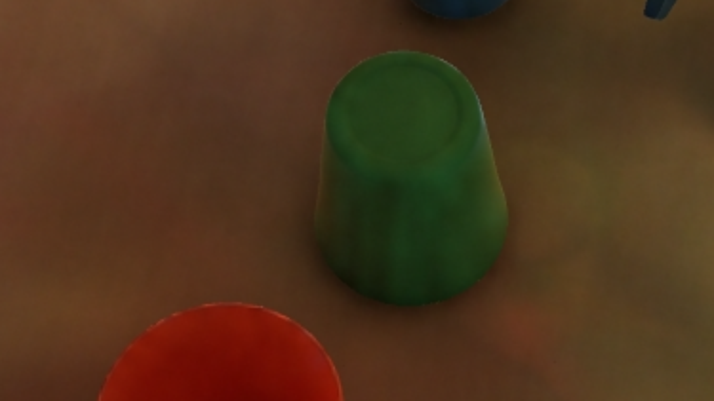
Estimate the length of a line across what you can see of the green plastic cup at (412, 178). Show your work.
Real size: about 6.5 cm
Edge pixels: (319, 178), (498, 178)
Size in the image = 498 - 319 = 179 px
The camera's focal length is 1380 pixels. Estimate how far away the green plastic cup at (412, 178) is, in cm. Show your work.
Distance = focal length * real size / size in the image = 1380 * 6.5 / 179 = 50.1 cm
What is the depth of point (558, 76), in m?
0.58
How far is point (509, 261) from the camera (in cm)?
54.5
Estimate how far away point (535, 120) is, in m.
0.57
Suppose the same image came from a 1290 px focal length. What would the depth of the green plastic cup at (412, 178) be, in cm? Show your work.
Distance = focal length * real size / size in the image = 1290 * 6.5 / 179 = 46.8 cm
